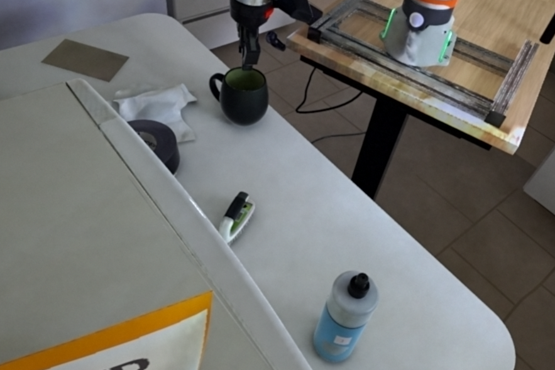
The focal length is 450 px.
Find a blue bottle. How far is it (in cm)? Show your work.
Location: (334, 344)
Edges: (324, 306), (365, 326)
Size in pixels = sqrt((365 - 324)**2 + (326 - 306)**2) = 46 px
Physical size ~ 6.0 cm
Distance = focal length * physical size / size in pixels = 450 * 6.0 / 46 = 58.7 cm
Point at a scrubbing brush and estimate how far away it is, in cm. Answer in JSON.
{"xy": [229, 228], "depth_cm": 76.0}
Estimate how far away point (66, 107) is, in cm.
54.5
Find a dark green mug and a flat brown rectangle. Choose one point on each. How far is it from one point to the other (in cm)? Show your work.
Dark green mug: at (248, 103), depth ~ 93.2 cm
Flat brown rectangle: at (81, 54), depth ~ 109.5 cm
Offset across the image ~ 44.7 cm
Depth offset = 109.5 - 93.2 = 16.3 cm
Distance = sqrt(offset across the image**2 + depth offset**2) = sqrt(44.7**2 + 16.3**2) = 47.6 cm
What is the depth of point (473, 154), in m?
2.171
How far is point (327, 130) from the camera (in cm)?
214.3
